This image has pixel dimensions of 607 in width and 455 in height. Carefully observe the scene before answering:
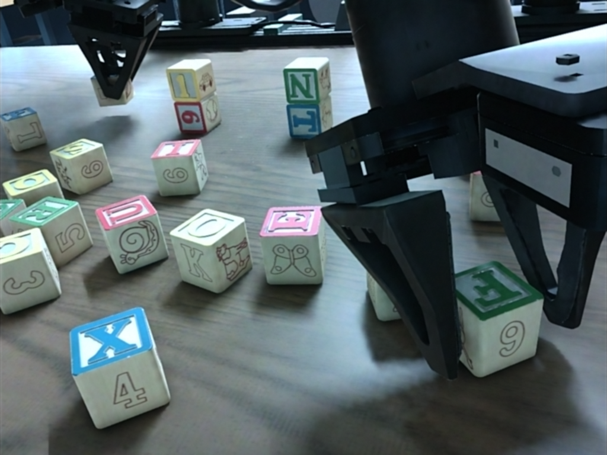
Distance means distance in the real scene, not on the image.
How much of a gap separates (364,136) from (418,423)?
10.9 centimetres

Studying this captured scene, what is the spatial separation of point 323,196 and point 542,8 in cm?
55.8

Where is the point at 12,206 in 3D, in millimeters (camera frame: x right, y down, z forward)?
(-179, -13, 330)

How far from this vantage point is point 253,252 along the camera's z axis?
0.31 metres

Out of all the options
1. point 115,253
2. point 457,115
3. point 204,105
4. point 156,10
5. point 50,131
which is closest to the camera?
point 457,115

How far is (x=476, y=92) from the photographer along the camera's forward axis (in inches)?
6.68

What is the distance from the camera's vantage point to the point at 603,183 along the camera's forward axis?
0.11 metres

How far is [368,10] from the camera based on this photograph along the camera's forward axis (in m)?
0.18

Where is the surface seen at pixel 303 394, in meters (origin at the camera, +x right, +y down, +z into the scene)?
(0.000, 0.068, 0.216)

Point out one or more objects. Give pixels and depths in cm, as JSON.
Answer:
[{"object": "letter block", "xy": [291, 254], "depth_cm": 27.0}]

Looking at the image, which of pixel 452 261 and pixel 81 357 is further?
pixel 81 357

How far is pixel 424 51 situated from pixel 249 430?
151mm

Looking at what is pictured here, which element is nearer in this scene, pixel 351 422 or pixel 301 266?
pixel 351 422

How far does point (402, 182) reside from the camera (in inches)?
7.29

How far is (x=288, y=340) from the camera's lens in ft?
0.80

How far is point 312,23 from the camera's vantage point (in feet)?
2.52

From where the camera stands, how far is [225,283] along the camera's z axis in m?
0.28

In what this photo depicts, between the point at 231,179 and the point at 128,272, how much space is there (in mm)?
123
